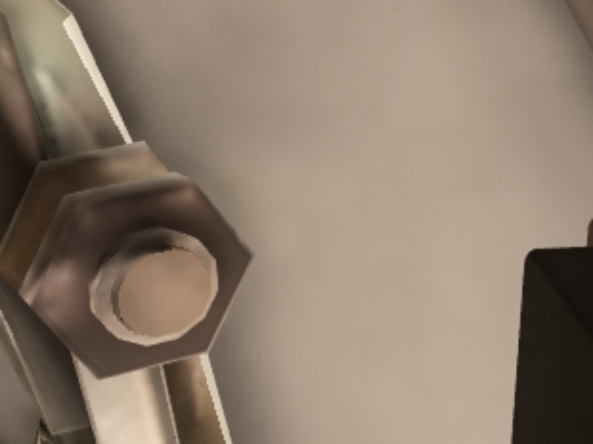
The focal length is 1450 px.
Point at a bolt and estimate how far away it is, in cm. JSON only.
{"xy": [140, 242], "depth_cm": 10.1}
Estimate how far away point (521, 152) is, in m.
0.134
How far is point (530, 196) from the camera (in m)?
0.135
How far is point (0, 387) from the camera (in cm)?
14.1
